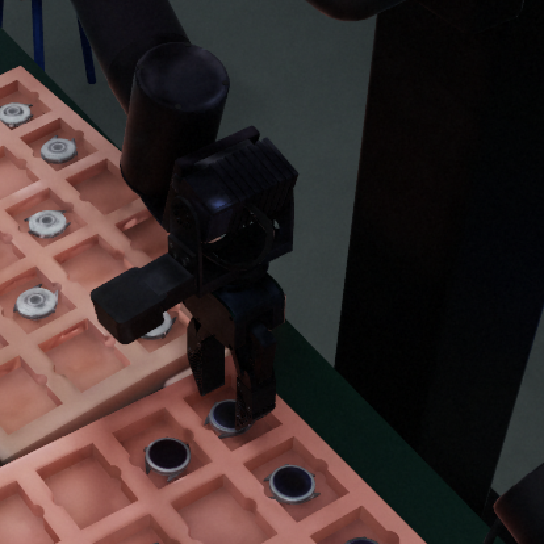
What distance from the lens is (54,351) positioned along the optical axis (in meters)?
1.173

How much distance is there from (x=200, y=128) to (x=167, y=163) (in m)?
0.047

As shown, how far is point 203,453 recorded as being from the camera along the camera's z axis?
108.6 centimetres

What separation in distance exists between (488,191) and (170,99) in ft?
1.148

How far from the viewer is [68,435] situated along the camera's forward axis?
108.1cm

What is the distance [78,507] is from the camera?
104.3 cm

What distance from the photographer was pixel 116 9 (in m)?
0.989

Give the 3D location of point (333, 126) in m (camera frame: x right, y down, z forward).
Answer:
(0.137, -0.332, 2.776)

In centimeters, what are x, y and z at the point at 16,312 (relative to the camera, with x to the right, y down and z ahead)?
(-26.4, 4.1, 121.2)

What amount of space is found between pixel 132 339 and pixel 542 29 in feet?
1.417

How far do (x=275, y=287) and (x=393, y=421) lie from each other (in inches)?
16.63

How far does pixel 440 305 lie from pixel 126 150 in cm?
38.9

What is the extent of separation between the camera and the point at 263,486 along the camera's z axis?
41.61 inches

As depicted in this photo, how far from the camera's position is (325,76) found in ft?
9.589

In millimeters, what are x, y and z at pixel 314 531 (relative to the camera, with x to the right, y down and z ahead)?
(37, 224, 1025)

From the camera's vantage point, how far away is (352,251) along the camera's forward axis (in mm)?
1301

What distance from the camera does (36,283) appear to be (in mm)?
1244
